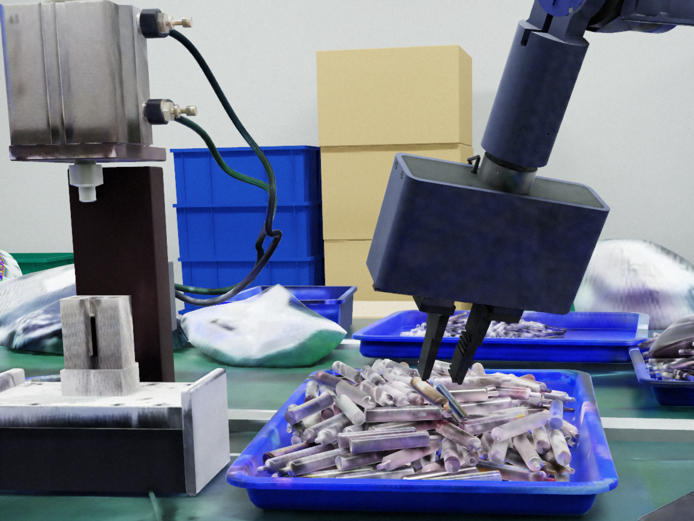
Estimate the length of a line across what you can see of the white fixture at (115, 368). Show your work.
True span ~ 14.6 cm
Edges: (115, 295), (115, 491)
Apparent span = 491 - 295 = 196 px
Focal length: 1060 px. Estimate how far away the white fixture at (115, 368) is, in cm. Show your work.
Depth = focal length * true span / apparent span = 1060 * 14.6 / 196 = 79.0 cm
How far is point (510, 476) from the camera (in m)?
0.73
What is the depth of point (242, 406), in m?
1.06
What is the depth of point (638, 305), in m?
1.57
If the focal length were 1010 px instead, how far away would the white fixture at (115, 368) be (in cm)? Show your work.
Depth = focal length * true span / apparent span = 1010 * 14.6 / 196 = 75.2 cm
